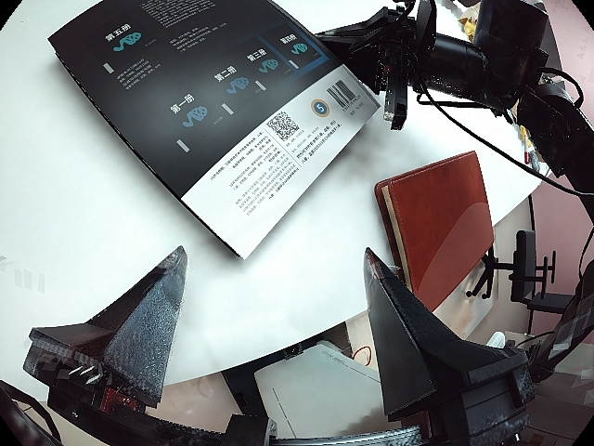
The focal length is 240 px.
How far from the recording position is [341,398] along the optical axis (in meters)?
0.53

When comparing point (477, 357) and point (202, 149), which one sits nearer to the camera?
point (477, 357)

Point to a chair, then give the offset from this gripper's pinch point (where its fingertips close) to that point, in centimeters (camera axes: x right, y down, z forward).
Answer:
(527, 250), offset (161.6, 17.5, 103.3)

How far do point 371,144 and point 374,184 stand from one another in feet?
0.13

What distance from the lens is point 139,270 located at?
13.4cm

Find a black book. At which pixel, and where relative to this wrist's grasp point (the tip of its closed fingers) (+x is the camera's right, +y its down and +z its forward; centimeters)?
(266, 90), offset (-0.9, -10.6, 3.6)

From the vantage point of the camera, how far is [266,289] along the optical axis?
16.8 centimetres

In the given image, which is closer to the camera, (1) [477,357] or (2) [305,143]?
(1) [477,357]

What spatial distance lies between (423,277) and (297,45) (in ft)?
0.78

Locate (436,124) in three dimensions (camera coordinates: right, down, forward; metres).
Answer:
(0.188, -0.133, 0.272)

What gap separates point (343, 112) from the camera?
0.575ft

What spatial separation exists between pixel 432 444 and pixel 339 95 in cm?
21.5

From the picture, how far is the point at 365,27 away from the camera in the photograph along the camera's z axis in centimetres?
16.3

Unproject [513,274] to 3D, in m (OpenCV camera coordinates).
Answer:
(1.537, 0.365, 1.217)

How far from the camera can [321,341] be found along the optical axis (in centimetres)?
86.5

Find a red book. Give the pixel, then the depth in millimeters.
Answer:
(443, 237), 225 millimeters

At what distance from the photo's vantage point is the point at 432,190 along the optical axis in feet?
0.72

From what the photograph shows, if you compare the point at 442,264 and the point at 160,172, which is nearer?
the point at 160,172

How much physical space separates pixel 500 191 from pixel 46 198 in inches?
25.02

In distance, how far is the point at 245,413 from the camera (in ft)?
2.37
